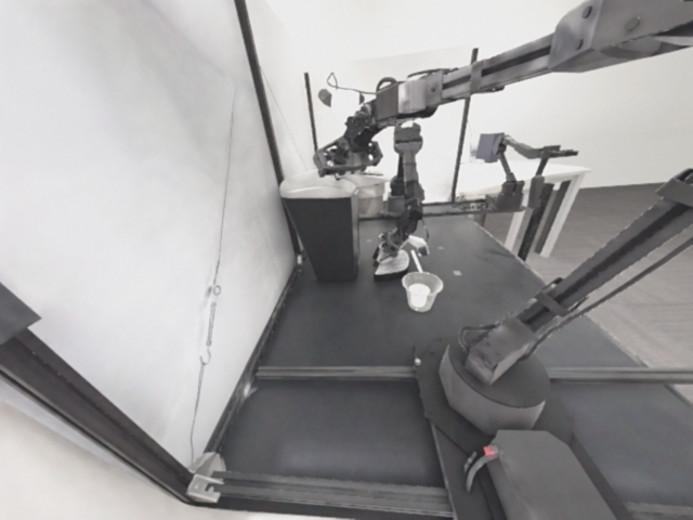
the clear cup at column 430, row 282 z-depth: 22.5in
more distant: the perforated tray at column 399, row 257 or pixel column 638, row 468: The perforated tray at column 399, row 257
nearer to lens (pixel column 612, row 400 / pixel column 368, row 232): Pixel column 612, row 400
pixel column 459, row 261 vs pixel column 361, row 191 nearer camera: Pixel column 361, row 191
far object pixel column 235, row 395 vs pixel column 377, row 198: Pixel column 377, row 198
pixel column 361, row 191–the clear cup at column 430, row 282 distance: 12.2in
